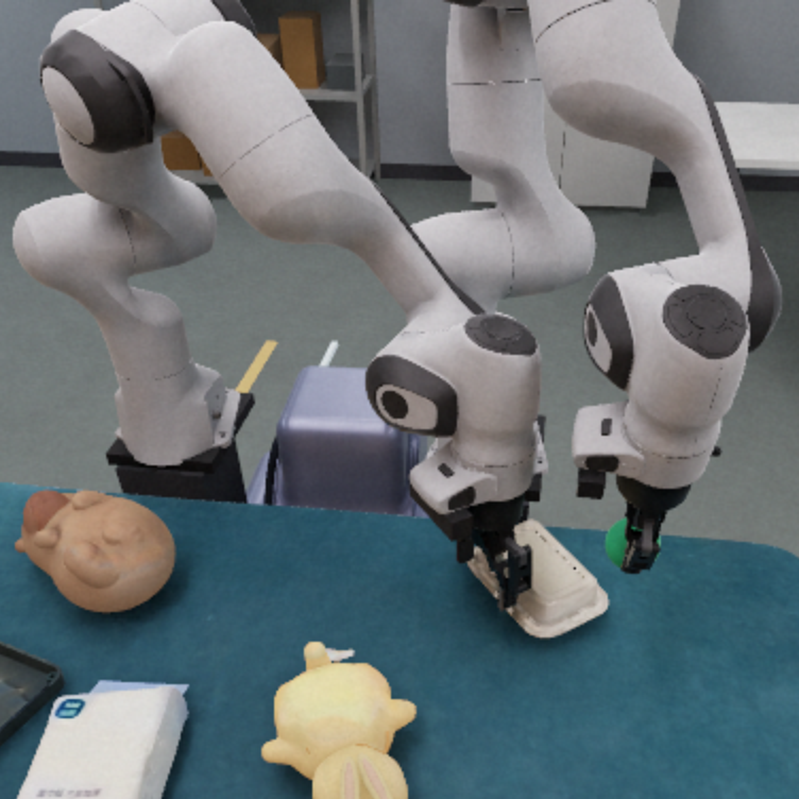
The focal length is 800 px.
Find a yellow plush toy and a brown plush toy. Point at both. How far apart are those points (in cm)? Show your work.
Yellow plush toy: at (351, 780), depth ≈ 73.2 cm
Brown plush toy: at (60, 534), depth ≈ 94.8 cm
Gap in the image plane ≈ 43.1 cm
Depth gap = 94.8 − 73.2 = 21.6 cm
Distance = √(gap in the image plane² + depth gap²) = √(43.1² + 21.6²) = 48.2 cm
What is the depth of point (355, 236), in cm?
81.4
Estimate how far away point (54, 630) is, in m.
0.982
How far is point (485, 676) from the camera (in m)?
0.932
